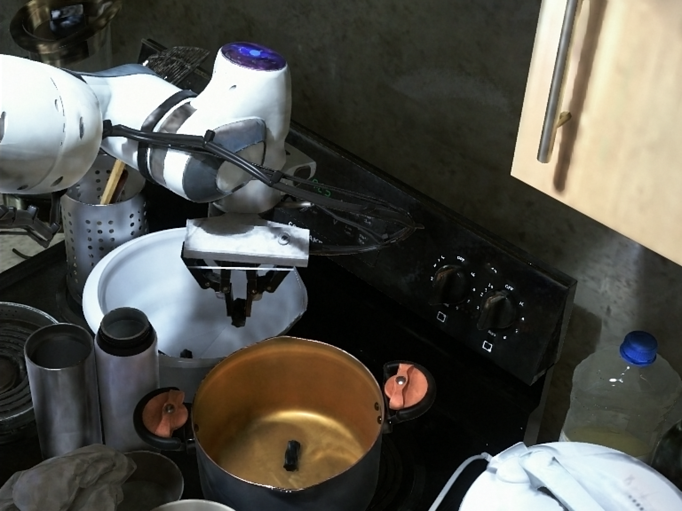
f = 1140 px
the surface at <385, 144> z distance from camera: 1.55 meters
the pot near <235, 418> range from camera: 1.46 meters
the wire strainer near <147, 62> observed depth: 1.53 meters
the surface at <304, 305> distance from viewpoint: 1.51 meters
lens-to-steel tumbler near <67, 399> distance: 1.32 meters
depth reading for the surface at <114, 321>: 1.34 meters
